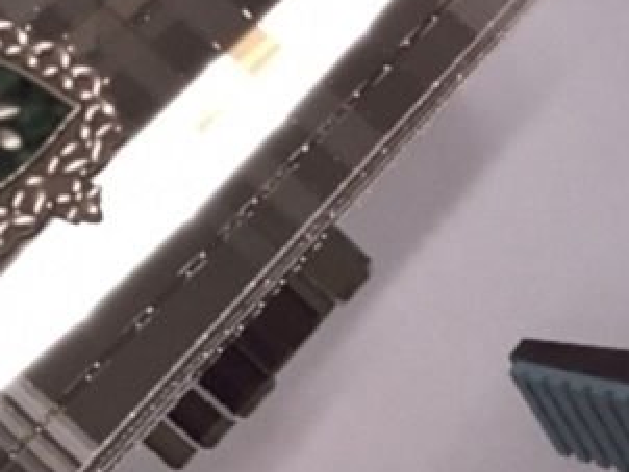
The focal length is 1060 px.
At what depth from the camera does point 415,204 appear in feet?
0.91

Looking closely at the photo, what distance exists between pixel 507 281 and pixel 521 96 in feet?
0.18

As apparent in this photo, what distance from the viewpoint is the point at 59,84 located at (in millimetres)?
141

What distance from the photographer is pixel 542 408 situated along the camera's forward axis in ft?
0.63

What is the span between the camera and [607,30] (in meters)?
0.31

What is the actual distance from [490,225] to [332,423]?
2.71 inches

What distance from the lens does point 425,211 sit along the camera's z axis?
0.908ft

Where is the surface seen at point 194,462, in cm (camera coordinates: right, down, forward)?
(-2.7, 5.2, 24.0)

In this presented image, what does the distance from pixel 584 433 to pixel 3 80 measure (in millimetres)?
113

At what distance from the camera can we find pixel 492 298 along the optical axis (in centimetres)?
27.4

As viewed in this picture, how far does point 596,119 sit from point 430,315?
0.08 metres

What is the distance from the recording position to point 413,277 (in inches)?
10.63

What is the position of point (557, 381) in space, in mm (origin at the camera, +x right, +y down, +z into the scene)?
(40, 24, 181)

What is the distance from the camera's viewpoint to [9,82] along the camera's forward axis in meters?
0.14

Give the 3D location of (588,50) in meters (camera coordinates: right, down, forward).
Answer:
(0.077, -0.052, 0.307)

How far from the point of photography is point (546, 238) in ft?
0.93

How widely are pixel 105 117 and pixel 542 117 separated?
181 millimetres

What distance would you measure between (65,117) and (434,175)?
0.512ft
